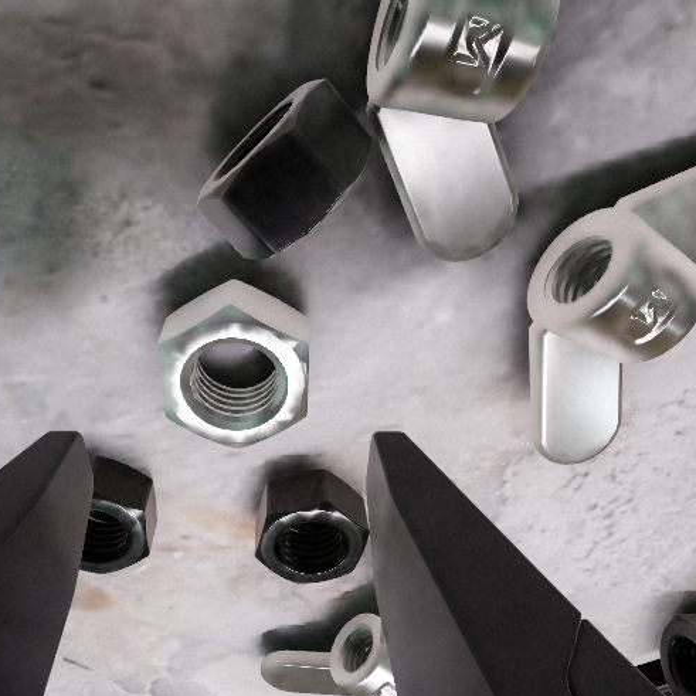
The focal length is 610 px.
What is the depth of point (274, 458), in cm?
12.2
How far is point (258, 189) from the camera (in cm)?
7.3
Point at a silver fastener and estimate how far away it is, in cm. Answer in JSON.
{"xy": [417, 64], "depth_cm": 6.8}
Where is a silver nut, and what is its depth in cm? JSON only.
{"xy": [279, 399], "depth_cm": 10.0}
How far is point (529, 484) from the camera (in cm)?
12.6
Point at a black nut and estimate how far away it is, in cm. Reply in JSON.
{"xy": [279, 152], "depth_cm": 7.1}
